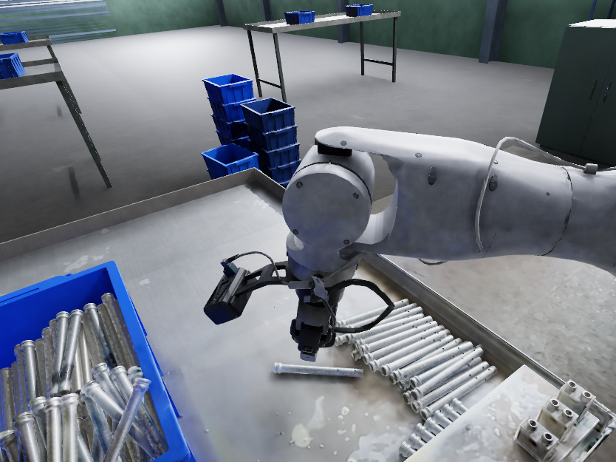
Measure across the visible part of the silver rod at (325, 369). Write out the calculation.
Real size: about 12.9 cm
Edges: (273, 367), (363, 372)
Apparent size = sqrt((363 - 273)^2 + (372 - 367)^2) = 90 px
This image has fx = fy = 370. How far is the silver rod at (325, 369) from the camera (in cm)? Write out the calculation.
Distance from the camera = focal length * real size / apparent size = 370 * 12.9 / 90 = 53.0 cm
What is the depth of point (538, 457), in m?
0.38
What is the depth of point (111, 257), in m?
0.79
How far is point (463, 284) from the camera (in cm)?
194.8
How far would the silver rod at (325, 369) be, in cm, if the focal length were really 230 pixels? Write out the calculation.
Distance from the camera = focal length * real size / apparent size = 230 * 12.9 / 90 = 33.0 cm
